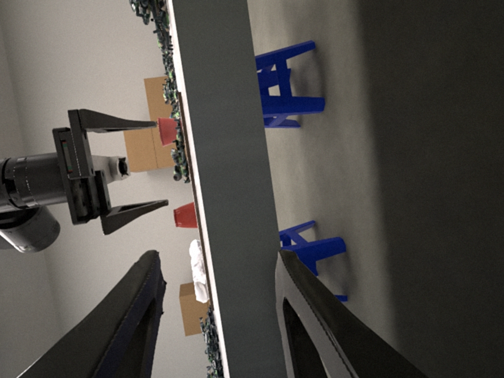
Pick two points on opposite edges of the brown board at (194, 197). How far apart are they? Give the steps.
True span ≈ 16.6 cm
Edges: (179, 91), (212, 311)
Span in the image = √((212 − 179)² + (311 − 91)²) = 222 px
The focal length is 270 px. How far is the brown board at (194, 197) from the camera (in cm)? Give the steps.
Depth = focal length × true span / span in the image = 270 × 16.6 / 222 = 20.2 cm
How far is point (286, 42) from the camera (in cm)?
167.5
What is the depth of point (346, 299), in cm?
141.7
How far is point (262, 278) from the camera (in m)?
0.11
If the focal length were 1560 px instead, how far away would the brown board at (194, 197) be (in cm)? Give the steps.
Depth = focal length × true span / span in the image = 1560 × 16.6 / 222 = 116.6 cm
